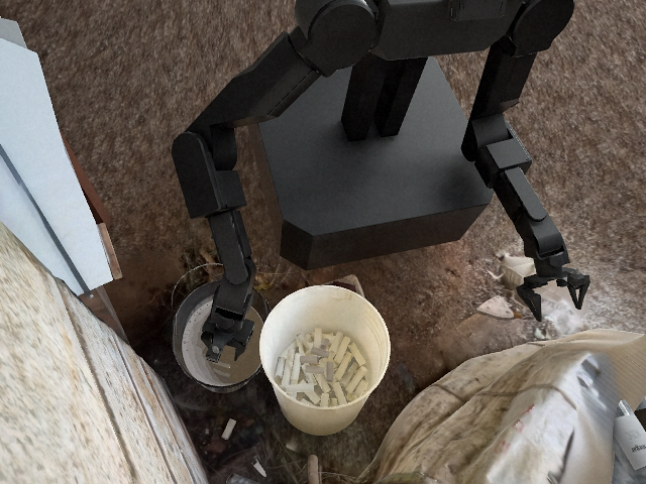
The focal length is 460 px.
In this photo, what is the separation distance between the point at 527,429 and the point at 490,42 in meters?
0.714

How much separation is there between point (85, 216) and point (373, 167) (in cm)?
74.8

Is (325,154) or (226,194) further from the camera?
(325,154)

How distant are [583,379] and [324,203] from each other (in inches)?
26.51

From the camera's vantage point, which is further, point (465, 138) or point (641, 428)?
point (465, 138)

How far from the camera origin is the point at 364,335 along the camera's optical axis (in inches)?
41.43

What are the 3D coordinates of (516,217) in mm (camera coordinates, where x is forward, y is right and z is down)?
(1116, 471, -60)

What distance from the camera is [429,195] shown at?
1.200m

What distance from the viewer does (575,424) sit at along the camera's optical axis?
83.3 centimetres

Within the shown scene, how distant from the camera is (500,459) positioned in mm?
758

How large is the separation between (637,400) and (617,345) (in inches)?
5.62

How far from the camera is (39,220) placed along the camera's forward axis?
661 mm

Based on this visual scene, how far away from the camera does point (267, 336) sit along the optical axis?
0.956 metres

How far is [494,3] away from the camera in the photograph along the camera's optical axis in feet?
2.365

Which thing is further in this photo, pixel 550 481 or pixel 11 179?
pixel 550 481

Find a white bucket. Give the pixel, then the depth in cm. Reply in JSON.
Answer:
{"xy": [280, 330], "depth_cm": 102.6}

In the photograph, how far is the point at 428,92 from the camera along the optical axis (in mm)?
1376

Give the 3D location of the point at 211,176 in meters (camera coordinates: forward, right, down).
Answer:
(0.885, -0.216, -0.126)

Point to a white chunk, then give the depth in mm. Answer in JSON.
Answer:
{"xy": [494, 308], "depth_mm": 1326}
